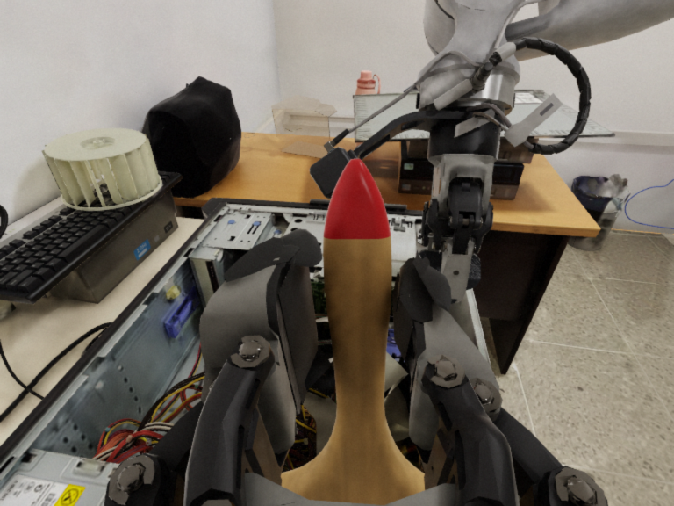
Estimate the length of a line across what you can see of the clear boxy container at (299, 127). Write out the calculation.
Actual size ~ 21.1 cm
Edge pixels: (294, 154), (306, 96)
Apparent size = sqrt((306 - 294)**2 + (154 - 96)**2) = 59 px
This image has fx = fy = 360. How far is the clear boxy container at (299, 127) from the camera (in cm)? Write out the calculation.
Distance = focal length * actual size / apparent size = 360 * 21.1 / 59 = 128.7 cm
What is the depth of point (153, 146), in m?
0.952
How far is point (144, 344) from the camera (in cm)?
47.4
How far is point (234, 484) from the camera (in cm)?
6.1
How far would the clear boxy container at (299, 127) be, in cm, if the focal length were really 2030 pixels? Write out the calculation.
Distance = focal length * actual size / apparent size = 2030 * 21.1 / 59 = 726.0 cm
